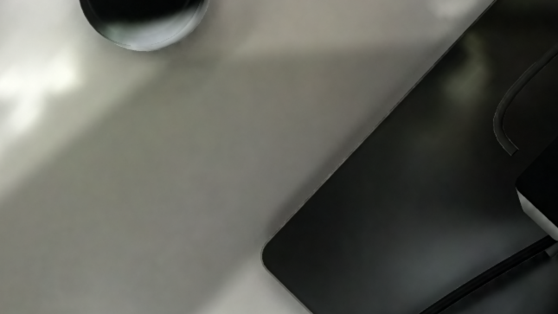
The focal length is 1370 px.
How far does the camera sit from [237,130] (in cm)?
68.9

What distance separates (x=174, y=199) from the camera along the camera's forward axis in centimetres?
69.3

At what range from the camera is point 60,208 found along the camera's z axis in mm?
703

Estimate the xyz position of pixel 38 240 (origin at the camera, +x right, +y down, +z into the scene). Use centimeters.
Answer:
(-12.3, 4.3, 70.5)

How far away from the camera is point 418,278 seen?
25.88 inches

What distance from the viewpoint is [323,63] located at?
2.241 ft

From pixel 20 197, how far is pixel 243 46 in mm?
139

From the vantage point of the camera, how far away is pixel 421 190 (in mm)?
658

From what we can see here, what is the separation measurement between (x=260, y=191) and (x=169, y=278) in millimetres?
64

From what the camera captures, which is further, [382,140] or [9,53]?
[9,53]

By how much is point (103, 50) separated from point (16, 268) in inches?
4.74

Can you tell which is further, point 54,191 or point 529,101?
point 54,191

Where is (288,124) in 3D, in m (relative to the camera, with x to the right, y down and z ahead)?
(0.005, -0.016, 0.685)

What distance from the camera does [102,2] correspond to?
67.9cm

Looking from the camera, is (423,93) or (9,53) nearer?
(423,93)

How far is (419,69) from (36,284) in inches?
8.77

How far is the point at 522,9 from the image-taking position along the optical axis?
0.654 m

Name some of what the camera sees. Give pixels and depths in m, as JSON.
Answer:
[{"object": "round black container", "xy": [130, 0], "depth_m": 0.676}]
